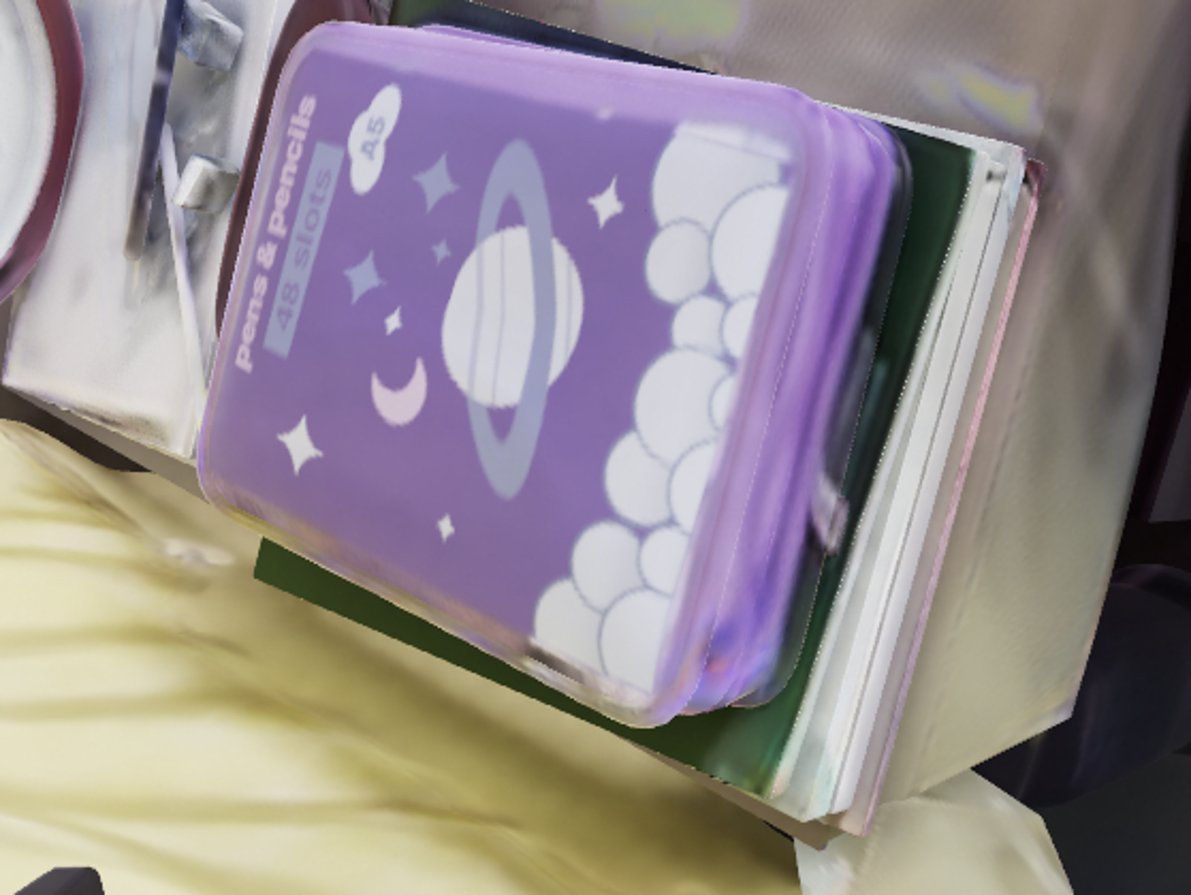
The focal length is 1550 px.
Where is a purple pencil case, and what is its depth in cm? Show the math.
Position in the image: (575, 526)
Opposite edges: (485, 651), (611, 60)
Size in pixels = sqrt((611 - 485)**2 + (651 - 60)**2) = 604 px
Actual size ~ 18.2 cm
Distance = focal length * actual size / size in pixels = 1550 * 18.2 / 604 = 46.7 cm
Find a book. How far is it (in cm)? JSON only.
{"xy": [859, 808], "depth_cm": 48.0}
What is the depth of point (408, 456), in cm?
48.5
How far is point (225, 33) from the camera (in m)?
0.625
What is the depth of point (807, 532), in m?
0.448
